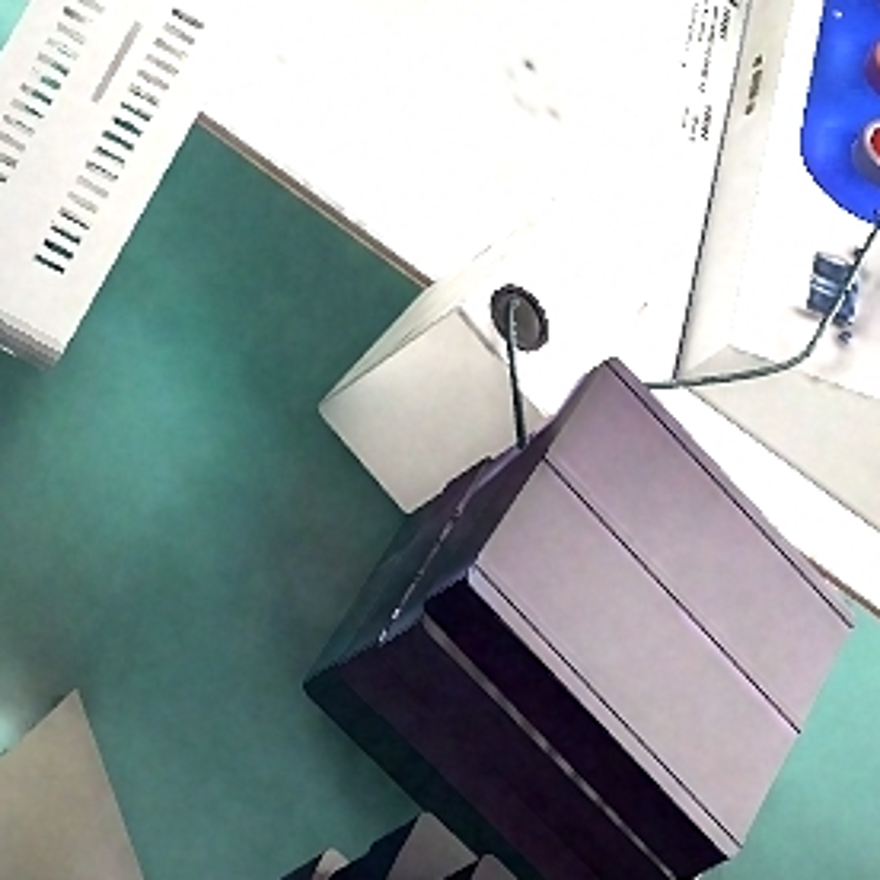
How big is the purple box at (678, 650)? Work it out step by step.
True size ≈ 12.9 cm
Edge pixels: (509, 472), (783, 761)
Size in the image = √((783 − 509)² + (761 − 472)²) = 398 px
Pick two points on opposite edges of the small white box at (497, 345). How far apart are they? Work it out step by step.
True size ≈ 11.4 cm
Edge pixels: (362, 462), (611, 248)
Size in the image = √((611 − 362)² + (462 − 248)²) = 328 px
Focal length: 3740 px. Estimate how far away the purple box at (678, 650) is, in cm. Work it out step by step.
Depth = focal length × true size / size in the image = 3740 × 12.9 / 398 = 121.2 cm
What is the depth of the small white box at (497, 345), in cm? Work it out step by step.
Depth = focal length × true size / size in the image = 3740 × 11.4 / 328 = 130.0 cm
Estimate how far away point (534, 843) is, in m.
1.20
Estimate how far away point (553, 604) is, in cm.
116.9
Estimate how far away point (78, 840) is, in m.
1.12
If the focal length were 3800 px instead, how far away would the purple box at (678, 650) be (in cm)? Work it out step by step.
Depth = focal length × true size / size in the image = 3800 × 12.9 / 398 = 123.2 cm
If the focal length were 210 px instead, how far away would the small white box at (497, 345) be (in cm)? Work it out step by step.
Depth = focal length × true size / size in the image = 210 × 11.4 / 328 = 7.3 cm
